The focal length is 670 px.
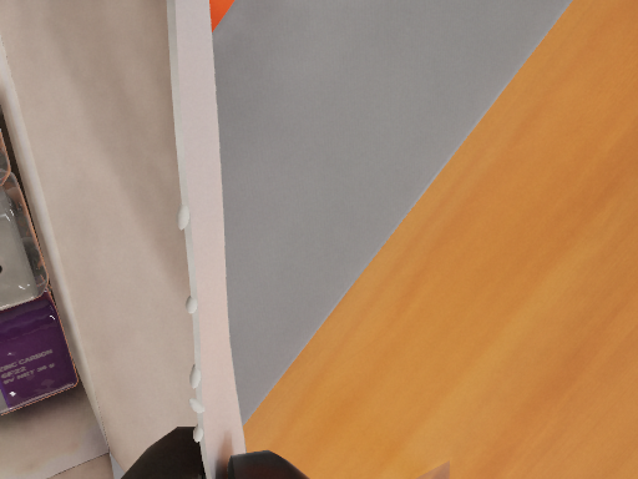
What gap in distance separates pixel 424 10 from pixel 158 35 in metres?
0.128

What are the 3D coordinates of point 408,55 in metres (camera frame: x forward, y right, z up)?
(0.174, 0.023, 0.048)

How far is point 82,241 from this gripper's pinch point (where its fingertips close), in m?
0.051

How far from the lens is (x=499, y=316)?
0.276 m

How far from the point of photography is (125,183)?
7.2cm

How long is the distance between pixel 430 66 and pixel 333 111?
0.031 m

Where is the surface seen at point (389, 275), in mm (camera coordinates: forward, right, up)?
(221, 23, -12)

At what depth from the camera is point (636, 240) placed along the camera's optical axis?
1.006 feet

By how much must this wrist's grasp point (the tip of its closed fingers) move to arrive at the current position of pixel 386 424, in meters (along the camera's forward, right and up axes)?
(0.204, 0.022, -0.055)

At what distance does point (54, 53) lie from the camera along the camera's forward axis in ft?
0.239

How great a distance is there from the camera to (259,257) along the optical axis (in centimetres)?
18.3

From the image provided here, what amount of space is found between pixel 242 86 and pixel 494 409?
229 millimetres

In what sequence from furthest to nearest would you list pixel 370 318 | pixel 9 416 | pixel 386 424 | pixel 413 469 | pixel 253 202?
1. pixel 413 469
2. pixel 386 424
3. pixel 370 318
4. pixel 253 202
5. pixel 9 416

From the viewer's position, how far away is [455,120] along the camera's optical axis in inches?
7.73

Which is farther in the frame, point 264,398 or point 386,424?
point 386,424

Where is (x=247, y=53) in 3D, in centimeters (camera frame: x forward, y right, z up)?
(14.8, -1.6, 4.1)

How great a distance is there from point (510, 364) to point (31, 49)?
0.883 feet

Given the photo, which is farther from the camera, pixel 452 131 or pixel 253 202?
pixel 452 131

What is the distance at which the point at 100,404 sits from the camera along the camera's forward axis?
0.126m

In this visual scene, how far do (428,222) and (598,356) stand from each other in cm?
19.1

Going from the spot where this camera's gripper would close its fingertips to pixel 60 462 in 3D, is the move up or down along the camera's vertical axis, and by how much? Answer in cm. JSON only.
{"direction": "down", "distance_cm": 2.4}

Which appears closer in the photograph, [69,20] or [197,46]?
[197,46]

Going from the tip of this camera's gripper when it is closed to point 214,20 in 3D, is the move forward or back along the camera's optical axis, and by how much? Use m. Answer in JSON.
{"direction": "forward", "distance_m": 0.071}

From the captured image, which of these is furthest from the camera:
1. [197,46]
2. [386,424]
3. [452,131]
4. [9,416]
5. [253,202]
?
[386,424]

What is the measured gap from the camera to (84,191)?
0.278 feet

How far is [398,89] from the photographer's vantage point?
0.178 metres
